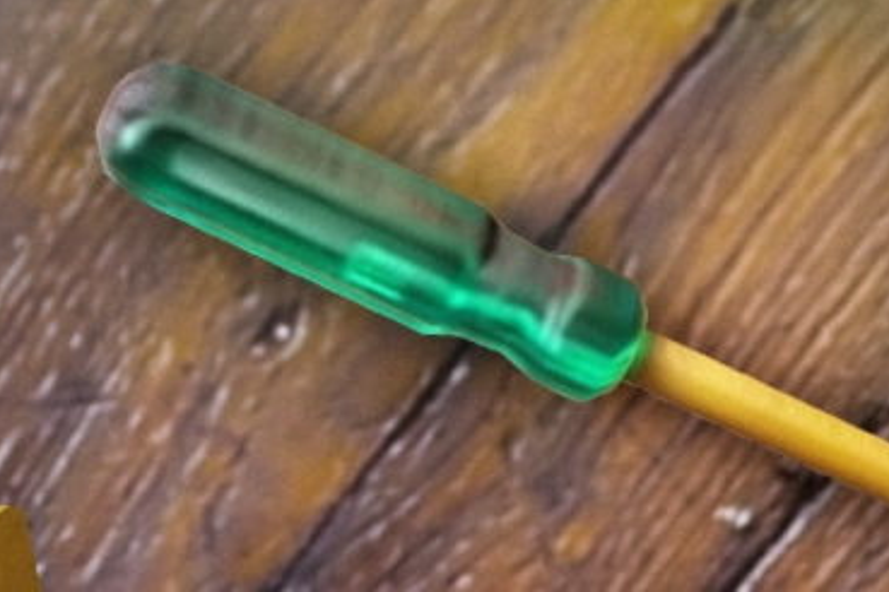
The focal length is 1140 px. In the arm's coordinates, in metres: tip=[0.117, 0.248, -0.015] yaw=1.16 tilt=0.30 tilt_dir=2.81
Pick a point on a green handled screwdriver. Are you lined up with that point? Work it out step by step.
Green handled screwdriver: pixel (478, 294)
Where the gripper would land: (504, 397)
Offset right in the image ≈ -0.004 m
Offset up in the image ≈ 0.018 m
Image right, in the arm's axes = (cos(yaw), sin(yaw)) = (cos(1.16), sin(1.16)) = (0.399, 0.917)
Image up, in the arm's axes = (-sin(yaw), cos(yaw)) = (-0.917, 0.399)
Move = offset right × image right + offset up × image up = -0.004 × (0.399, 0.917) + 0.018 × (-0.917, 0.399) = (-0.018, 0.004) m
New position = tip + move = (0.117, 0.248) + (-0.018, 0.004) = (0.099, 0.252) m
Distance to move = √((-0.018)² + 0.004²) = 0.018 m
Lined up (within 0.02 m)? 0.018 < 0.02, so yes
